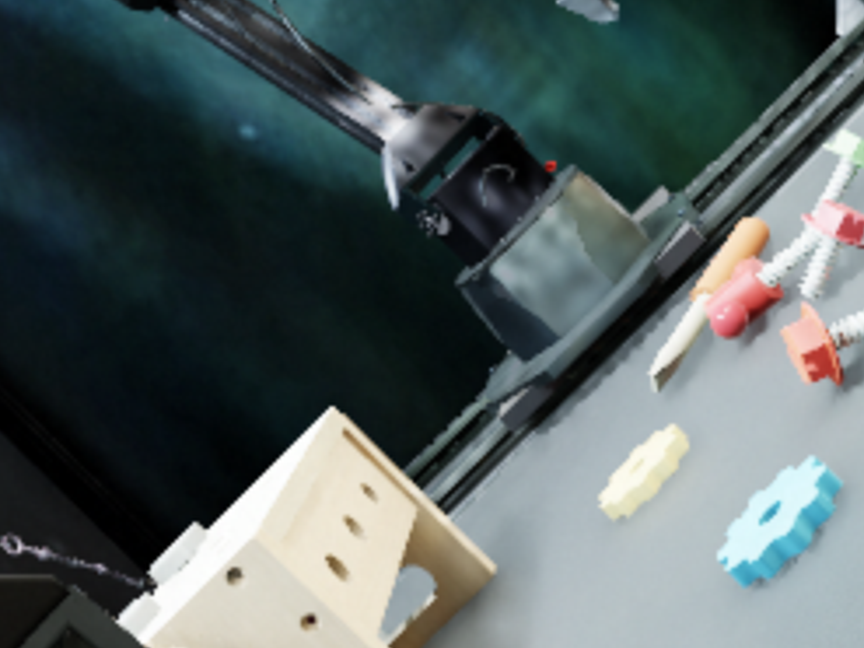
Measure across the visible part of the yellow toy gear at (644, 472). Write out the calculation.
Real span ≈ 5.3 cm
Opposite edges: (605, 512), (683, 434)
Span in pixels = √((683 − 605)² + (512 − 434)²) = 110 px
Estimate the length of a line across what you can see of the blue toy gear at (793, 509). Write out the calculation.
Real span ≈ 5.1 cm
Opposite edges: (729, 574), (832, 471)
Span in pixels = √((832 − 729)² + (574 − 471)²) = 146 px
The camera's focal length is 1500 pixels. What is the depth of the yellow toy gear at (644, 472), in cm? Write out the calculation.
Depth = focal length × real span / span in pixels = 1500 × 5.3 / 110 = 72.3 cm
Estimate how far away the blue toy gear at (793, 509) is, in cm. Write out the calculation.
Depth = focal length × real span / span in pixels = 1500 × 5.1 / 146 = 52.4 cm
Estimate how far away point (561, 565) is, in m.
0.73
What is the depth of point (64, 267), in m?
1.25
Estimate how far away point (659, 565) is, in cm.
61.8
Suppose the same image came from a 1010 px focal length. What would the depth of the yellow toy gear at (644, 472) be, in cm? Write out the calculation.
Depth = focal length × real span / span in pixels = 1010 × 5.3 / 110 = 48.7 cm
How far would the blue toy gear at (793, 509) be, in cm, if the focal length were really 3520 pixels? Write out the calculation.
Depth = focal length × real span / span in pixels = 3520 × 5.1 / 146 = 123.0 cm
